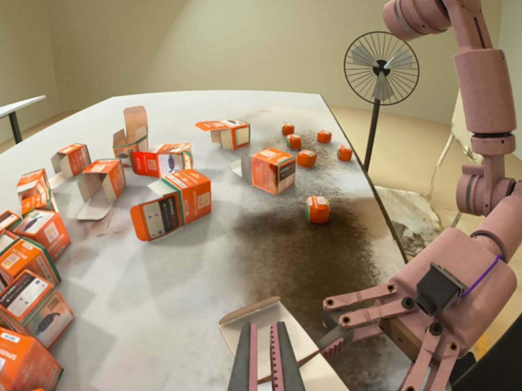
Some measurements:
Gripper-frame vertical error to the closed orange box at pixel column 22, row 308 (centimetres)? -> Down 1.8 centimeters
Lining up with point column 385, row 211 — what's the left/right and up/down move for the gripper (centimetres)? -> Right 18.3 centimeters and up 1.7 centimeters
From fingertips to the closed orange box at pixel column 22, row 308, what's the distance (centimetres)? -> 19.8 centimeters
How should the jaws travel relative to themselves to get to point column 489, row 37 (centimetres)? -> Right 26.7 centimeters, up 25.3 centimeters and forward 13.0 centimeters
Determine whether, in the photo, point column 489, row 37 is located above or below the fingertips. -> Above
